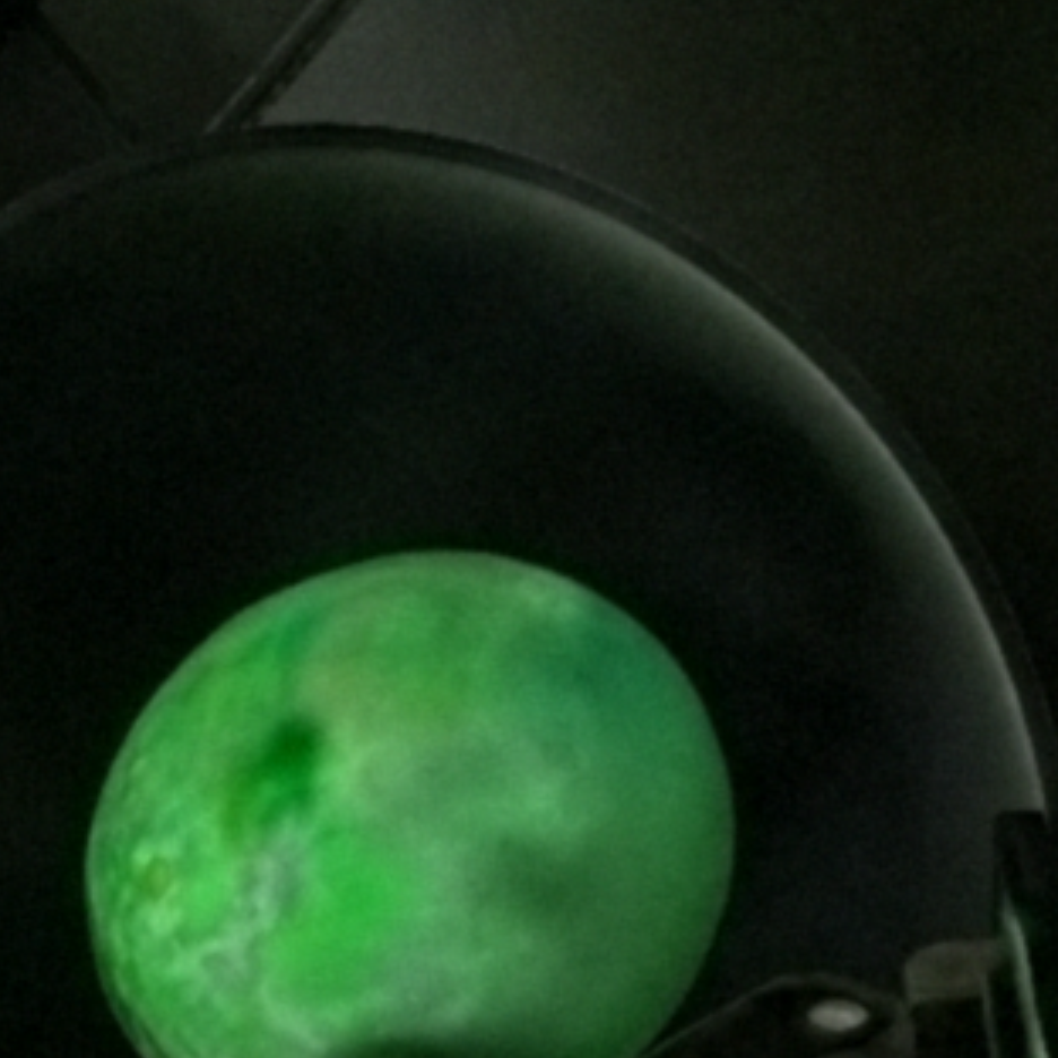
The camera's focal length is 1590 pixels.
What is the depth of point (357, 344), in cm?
21.7
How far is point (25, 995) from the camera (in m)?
0.23
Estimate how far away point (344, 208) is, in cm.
18.9
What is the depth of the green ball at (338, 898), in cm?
17.7
